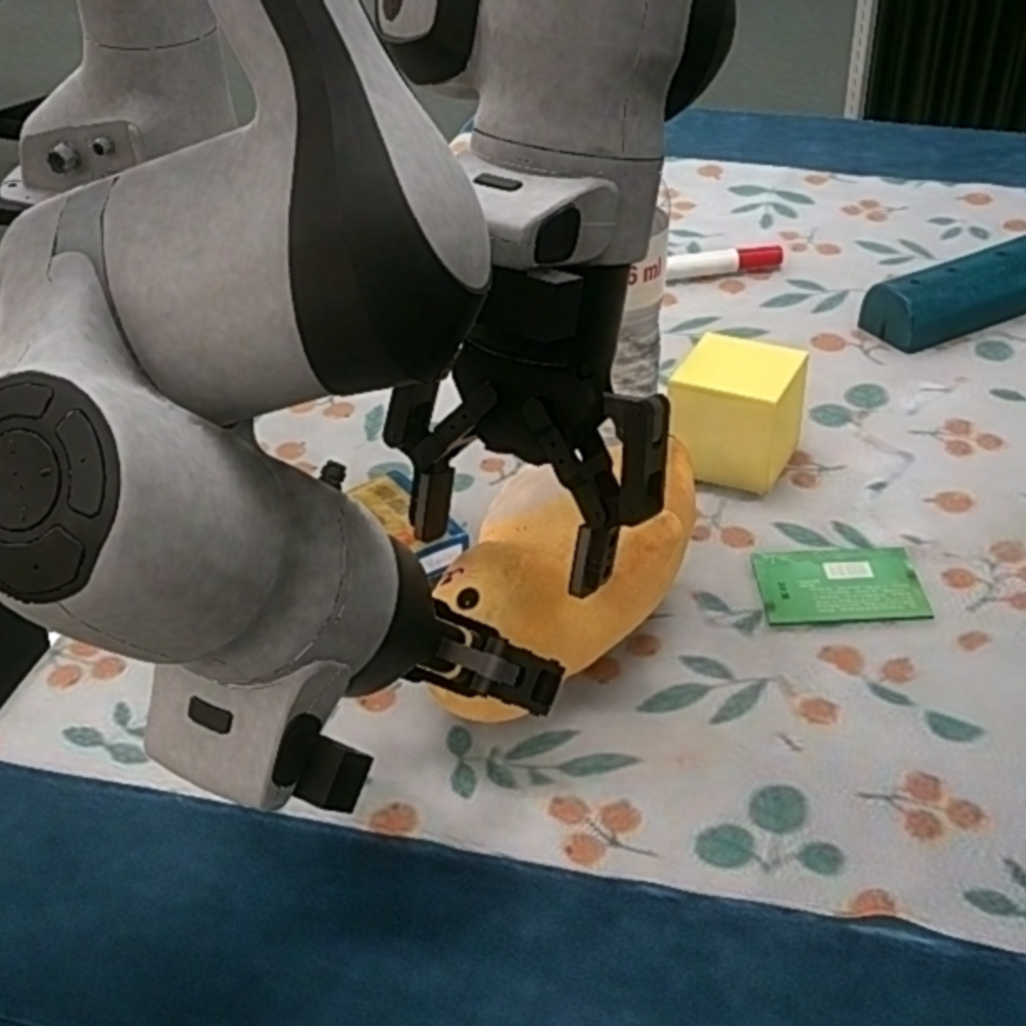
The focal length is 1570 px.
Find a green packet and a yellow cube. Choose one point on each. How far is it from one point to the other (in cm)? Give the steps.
Green packet: at (814, 589), depth ≈ 91.9 cm
Yellow cube: at (734, 442), depth ≈ 99.1 cm
Gap in the image plane ≈ 10.2 cm
Depth gap = 99.1 - 91.9 = 7.2 cm
Straight-line distance = √(gap in the image plane² + depth gap²) = √(10.2² + 7.2²) = 12.5 cm
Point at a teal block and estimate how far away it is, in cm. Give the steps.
Position in the image: (983, 274)
Edges: (953, 260), (977, 331)
Apparent size = √((977 - 953)² + (331 - 260)²) = 75 px
Physical size ≈ 5.6 cm
Depth = focal length × physical size / apparent size = 1570 × 5.6 / 75 = 117.2 cm
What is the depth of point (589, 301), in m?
0.706
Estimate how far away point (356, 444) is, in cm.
106.1
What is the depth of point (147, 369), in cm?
53.3
